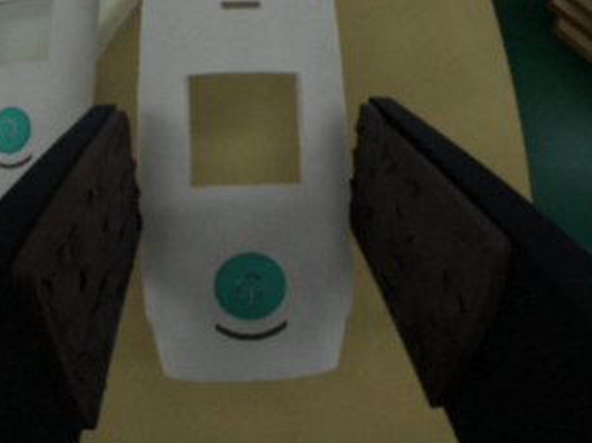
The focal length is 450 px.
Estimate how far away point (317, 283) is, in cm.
7.6
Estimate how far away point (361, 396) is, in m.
0.11
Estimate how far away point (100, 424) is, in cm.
11.1
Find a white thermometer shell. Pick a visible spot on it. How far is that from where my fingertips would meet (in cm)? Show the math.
Where the fingertips would meet: pixel (245, 169), depth ≈ 8.0 cm
White thermometer shell: pixel (266, 289), depth ≈ 7.3 cm
Forward = object depth - fingertip depth = 7.3 - 8.0 = -0.7 cm
Right of the fingertips ≈ 0.4 cm
Down from the fingertips ≈ 2.0 cm
Total distance = √(forward² + right² + down²) = √((-0.7)² + 0.4² + 2.0²) = 2.2 cm
